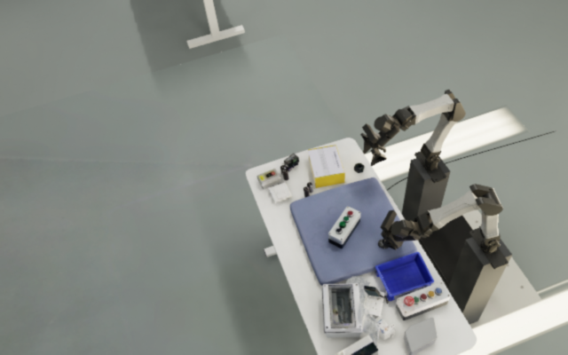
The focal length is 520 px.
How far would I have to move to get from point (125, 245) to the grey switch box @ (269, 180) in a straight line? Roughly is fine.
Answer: 126 cm.
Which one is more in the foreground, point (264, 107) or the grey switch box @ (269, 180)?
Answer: The grey switch box @ (269, 180).
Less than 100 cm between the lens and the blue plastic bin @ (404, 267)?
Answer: No.
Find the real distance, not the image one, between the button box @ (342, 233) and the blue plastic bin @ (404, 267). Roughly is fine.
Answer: 30 cm.
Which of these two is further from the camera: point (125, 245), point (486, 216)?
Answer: Point (125, 245).
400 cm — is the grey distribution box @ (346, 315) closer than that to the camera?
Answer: Yes.
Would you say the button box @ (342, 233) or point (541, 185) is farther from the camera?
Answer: Point (541, 185).
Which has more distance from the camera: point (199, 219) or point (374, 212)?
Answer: Point (199, 219).
